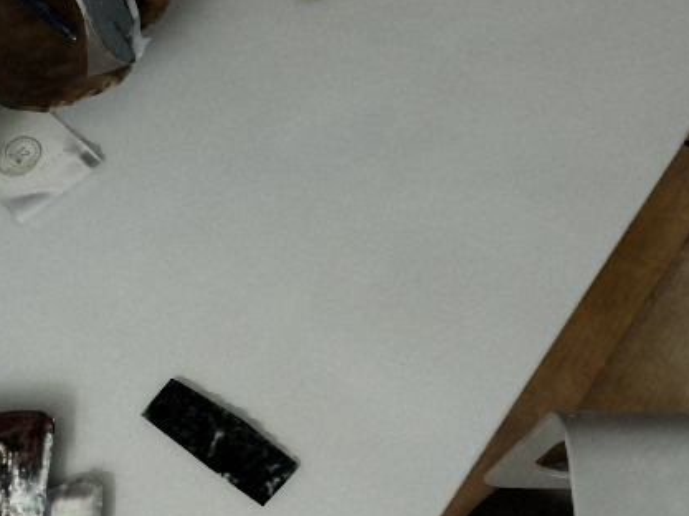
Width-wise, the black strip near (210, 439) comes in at 0.040 metres.
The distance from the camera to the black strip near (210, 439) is 0.779 metres.
